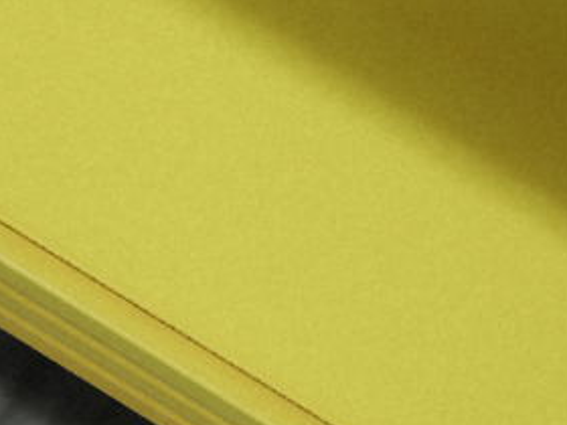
distance camera pixel (397,262)
Close to 943 millimetres.
how far away is pixel (487,173) from the camera in this shot
Maybe 954 millimetres.
What distance is pixel (432,219) from the camera at?
I'd say 948 millimetres.
For this image, determine the depth of pixel (260,274).
939 millimetres from the camera.
What's the range from the camera to pixel (43,175)?
Depth: 946 millimetres.
